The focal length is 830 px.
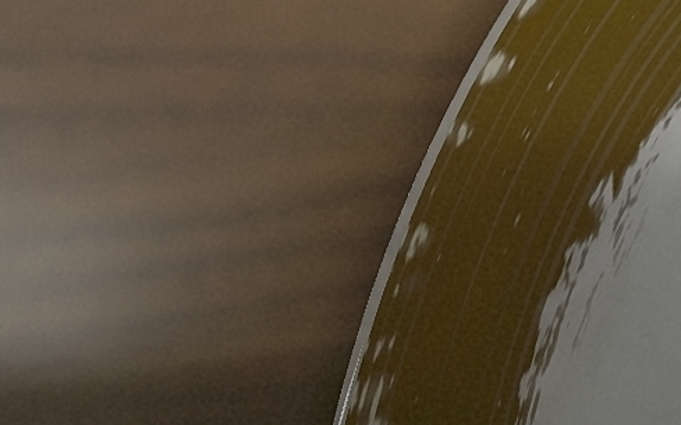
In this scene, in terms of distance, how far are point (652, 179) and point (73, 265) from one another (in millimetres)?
68

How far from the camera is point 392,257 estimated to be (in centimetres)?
7.7

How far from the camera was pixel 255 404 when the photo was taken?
10.0 centimetres

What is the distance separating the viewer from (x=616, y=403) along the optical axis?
0.100 metres

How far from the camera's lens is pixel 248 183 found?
0.098 m

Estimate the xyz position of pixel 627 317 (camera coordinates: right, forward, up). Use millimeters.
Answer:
(35, 99, -12)

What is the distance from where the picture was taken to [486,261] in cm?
8.6

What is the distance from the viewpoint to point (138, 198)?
95 mm

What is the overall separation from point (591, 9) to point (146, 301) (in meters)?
0.059

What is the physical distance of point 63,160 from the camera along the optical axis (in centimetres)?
9.3

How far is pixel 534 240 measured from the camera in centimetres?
8.9

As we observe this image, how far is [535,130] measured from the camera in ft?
0.282

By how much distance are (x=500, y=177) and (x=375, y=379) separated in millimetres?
24

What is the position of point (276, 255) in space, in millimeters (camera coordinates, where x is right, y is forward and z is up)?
(-8, 100, -5)

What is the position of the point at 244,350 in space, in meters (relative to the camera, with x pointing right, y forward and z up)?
(-0.011, 0.099, -0.016)

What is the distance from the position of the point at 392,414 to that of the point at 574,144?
0.035 metres

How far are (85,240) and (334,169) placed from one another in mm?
30

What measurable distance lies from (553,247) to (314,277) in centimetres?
2.9
